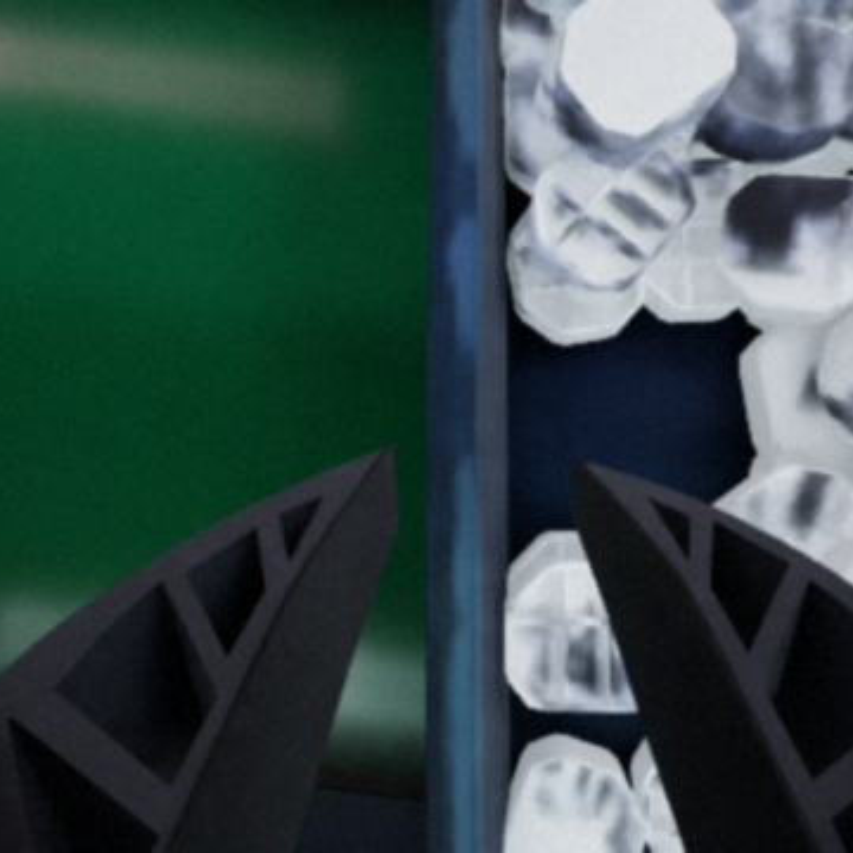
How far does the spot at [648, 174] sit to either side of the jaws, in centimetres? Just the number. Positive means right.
+4.6
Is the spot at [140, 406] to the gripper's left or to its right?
left
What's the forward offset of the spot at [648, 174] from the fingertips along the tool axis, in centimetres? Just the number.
11.4
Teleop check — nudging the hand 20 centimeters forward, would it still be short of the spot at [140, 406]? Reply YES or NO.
NO
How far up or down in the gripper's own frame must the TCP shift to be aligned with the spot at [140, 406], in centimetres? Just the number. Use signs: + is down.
+4.1
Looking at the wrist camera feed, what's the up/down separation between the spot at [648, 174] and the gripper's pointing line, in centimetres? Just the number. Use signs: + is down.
-3.4
